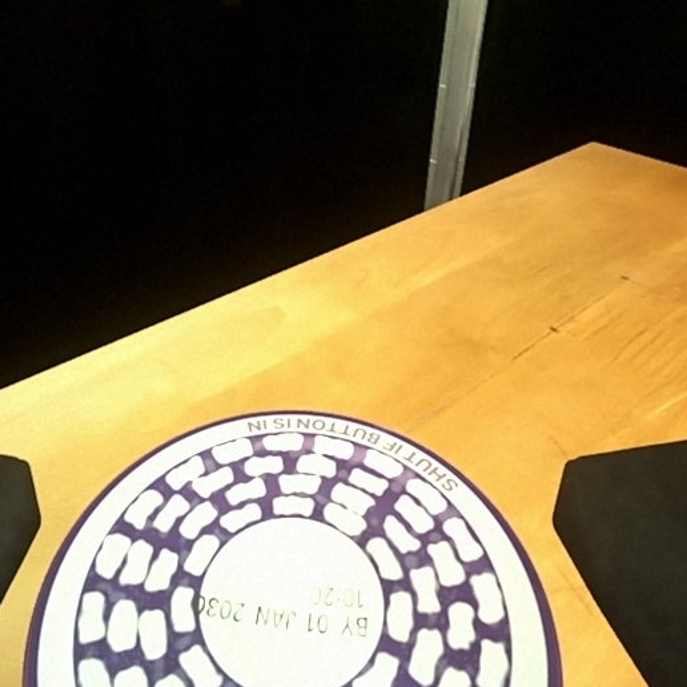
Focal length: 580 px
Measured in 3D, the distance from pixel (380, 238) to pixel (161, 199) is 11.0 inches.
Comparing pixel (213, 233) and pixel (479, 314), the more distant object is pixel (213, 233).
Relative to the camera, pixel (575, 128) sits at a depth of 24.8 inches.
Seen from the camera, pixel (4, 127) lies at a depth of 18.6 inches.
